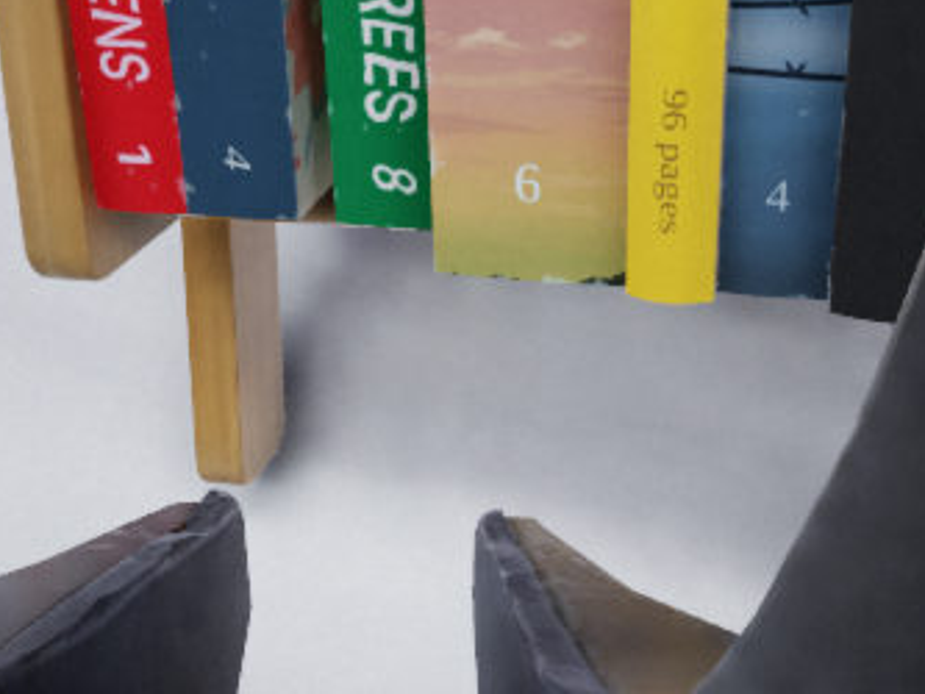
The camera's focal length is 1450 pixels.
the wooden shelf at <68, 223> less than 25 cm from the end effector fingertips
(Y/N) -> Y.
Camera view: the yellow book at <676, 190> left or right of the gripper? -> right
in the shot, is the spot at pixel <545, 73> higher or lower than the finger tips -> Higher.
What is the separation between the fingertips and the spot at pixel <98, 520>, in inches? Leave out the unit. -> 9.0
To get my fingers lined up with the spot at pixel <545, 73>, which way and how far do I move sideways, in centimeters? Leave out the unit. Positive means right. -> 2.1
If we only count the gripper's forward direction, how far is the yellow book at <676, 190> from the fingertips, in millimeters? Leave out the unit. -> 67
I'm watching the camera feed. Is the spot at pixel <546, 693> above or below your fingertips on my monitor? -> Below.
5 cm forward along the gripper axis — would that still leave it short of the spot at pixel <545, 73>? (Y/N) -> Y.
